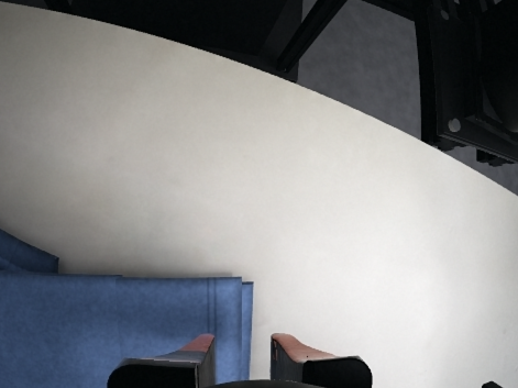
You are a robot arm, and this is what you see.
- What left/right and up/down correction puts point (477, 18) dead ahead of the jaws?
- Right 19.0 centimeters, up 21.7 centimeters
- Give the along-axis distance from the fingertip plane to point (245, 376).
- 3.2 centimeters
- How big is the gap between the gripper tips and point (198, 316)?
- 3.6 centimeters
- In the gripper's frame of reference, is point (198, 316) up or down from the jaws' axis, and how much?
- Up 1.3 centimeters
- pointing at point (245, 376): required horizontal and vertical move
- Right 0.3 centimeters, down 2.9 centimeters
